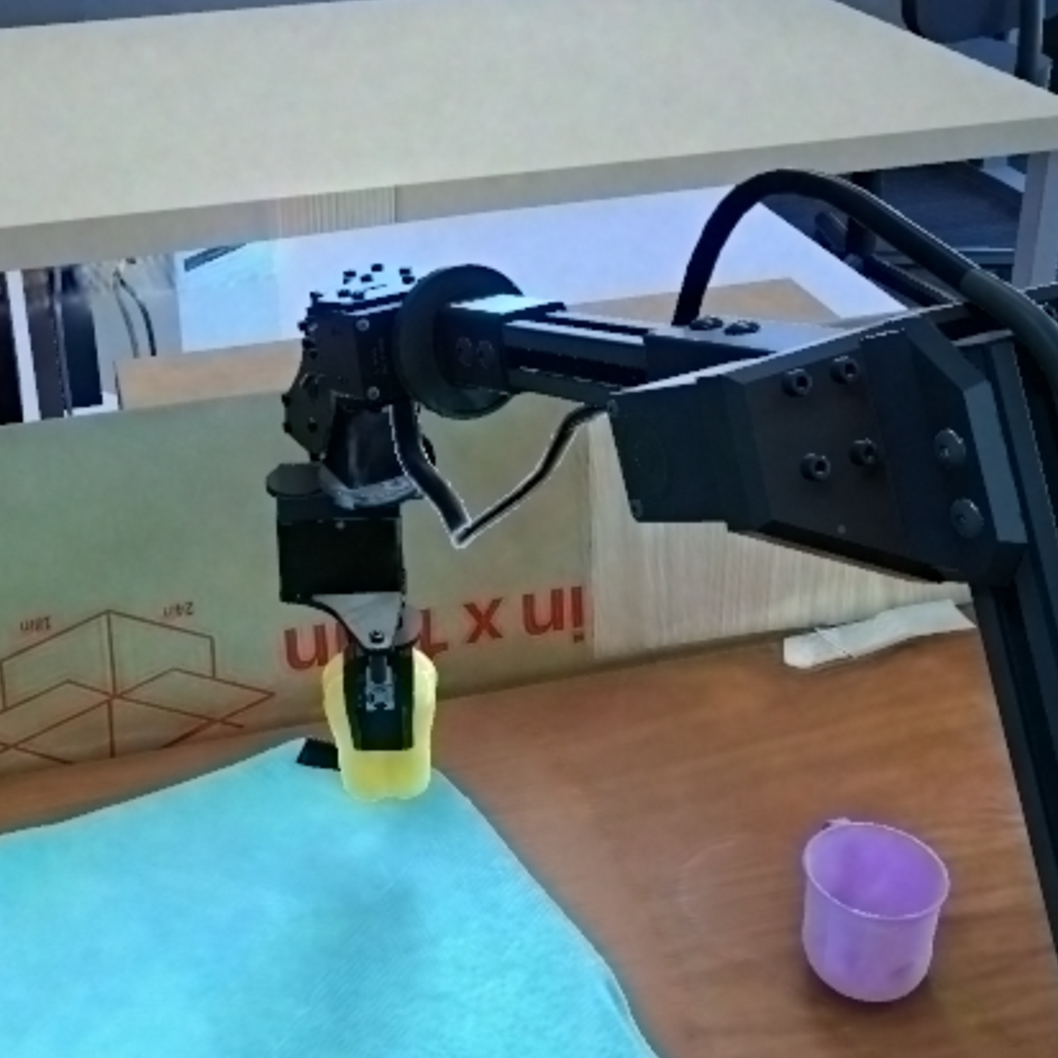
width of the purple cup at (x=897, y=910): 49 millimetres
